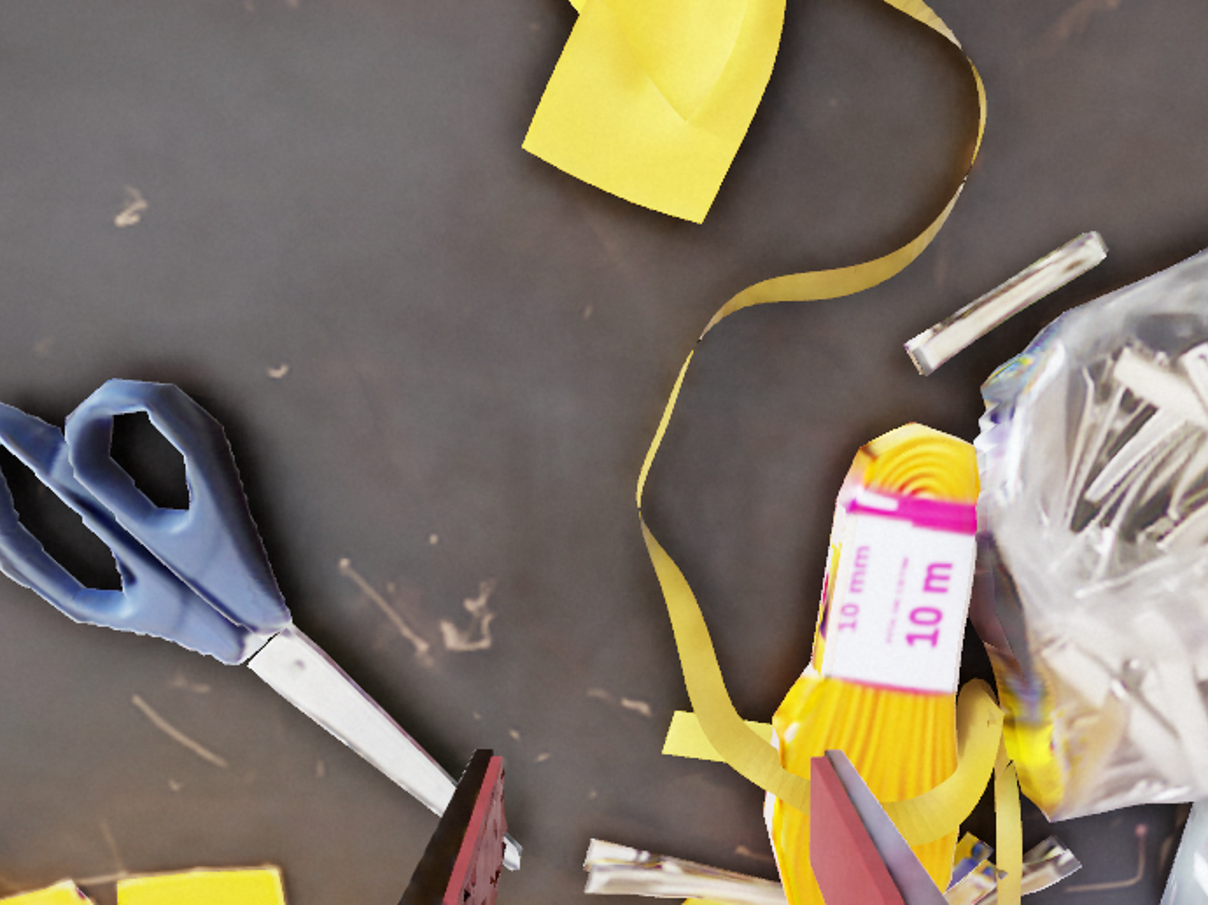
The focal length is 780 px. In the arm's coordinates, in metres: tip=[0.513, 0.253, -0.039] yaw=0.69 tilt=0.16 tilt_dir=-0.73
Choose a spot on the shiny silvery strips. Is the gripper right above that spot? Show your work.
Shiny silvery strips: pixel (669, 876)
Where the gripper would land: (649, 714)
Gap right in the picture ≈ 0.004 m
Gap up in the picture ≈ -0.039 m
Picture right, in the arm's axes = (cos(yaw), sin(yaw)) = (cos(0.69), sin(0.69)) = (0.771, 0.637)
Picture up, in the arm's axes = (-sin(yaw), cos(yaw)) = (-0.637, 0.771)
Move = gap right × picture right + gap up × picture up = 0.004 × (0.771, 0.637) + (-0.039) × (-0.637, 0.771) = (0.028, -0.028) m
Target = tip + move = (0.513, 0.253) + (0.028, -0.028) = (0.541, 0.225) m
Length of the move = √(0.028² + (-0.028)²) = 0.040 m
Lined up (within 0.02 m)? 0.040 ≥ 0.02, so no
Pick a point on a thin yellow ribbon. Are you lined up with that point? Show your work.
Thin yellow ribbon: pixel (942, 818)
Where the gripper would land: (649, 714)
Gap right in the picture ≈ 0.064 m
Gap up in the picture ≈ -0.017 m
Picture right, in the arm's axes = (cos(yaw), sin(yaw)) = (cos(0.69), sin(0.69)) = (0.771, 0.637)
Picture up, in the arm's axes = (-sin(yaw), cos(yaw)) = (-0.637, 0.771)
Move = gap right × picture right + gap up × picture up = 0.064 × (0.771, 0.637) + (-0.017) × (-0.637, 0.771) = (0.060, 0.028) m
Target = tip + move = (0.513, 0.253) + (0.060, 0.028) = (0.573, 0.281) m
Length of the move = √(0.060² + 0.028²) = 0.066 m
Lined up (within 0.02 m)? 0.066 ≥ 0.02, so no
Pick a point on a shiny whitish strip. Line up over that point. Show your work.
Shiny whitish strip: pixel (953, 329)
Where the gripper would land: (649, 714)
Gap right in the picture ≈ 0.062 m
Gap up in the picture ≈ 0.090 m
Picture right, in the arm's axes = (cos(yaw), sin(yaw)) = (cos(0.69), sin(0.69)) = (0.771, 0.637)
Picture up, in the arm's axes = (-sin(yaw), cos(yaw)) = (-0.637, 0.771)
Move = gap right × picture right + gap up × picture up = 0.062 × (0.771, 0.637) + 0.090 × (-0.637, 0.771) = (-0.010, 0.109) m
Target = tip + move = (0.513, 0.253) + (-0.010, 0.109) = (0.503, 0.362) m
Length of the move = √((-0.010)² + 0.109²) = 0.109 m
Lined up before moving (within 0.02 m)? 0.109 ≥ 0.02, so no
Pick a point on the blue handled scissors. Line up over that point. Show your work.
Blue handled scissors: pixel (221, 594)
Where the gripper would land: (649, 714)
Gap right in the picture ≈ -0.091 m
Gap up in the picture ≈ 0.036 m
Picture right, in the arm's axes = (cos(yaw), sin(yaw)) = (cos(0.69), sin(0.69)) = (0.771, 0.637)
Picture up, in the arm's axes = (-sin(yaw), cos(yaw)) = (-0.637, 0.771)
Move = gap right × picture right + gap up × picture up = -0.091 × (0.771, 0.637) + 0.036 × (-0.637, 0.771) = (-0.093, -0.030) m
Target = tip + move = (0.513, 0.253) + (-0.093, -0.030) = (0.420, 0.223) m
Length of the move = √((-0.093)² + (-0.030)²) = 0.098 m
Lined up before moving (within 0.02 m)? 0.098 ≥ 0.02, so no
